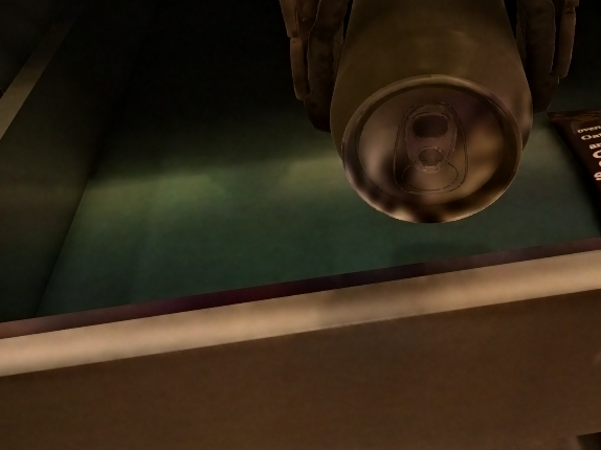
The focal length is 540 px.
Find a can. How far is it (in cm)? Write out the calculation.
Position in the image: (405, 100)
Endpoints: (330, 111), (532, 111)
Size in pixels = 532 − 330 = 202 px
True size ≈ 6.3 cm
Depth = focal length × true size ÷ size in pixels = 540 × 6.3 ÷ 202 = 16.8 cm
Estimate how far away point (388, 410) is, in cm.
23.9
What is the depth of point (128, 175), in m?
0.420
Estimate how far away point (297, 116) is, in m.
0.462
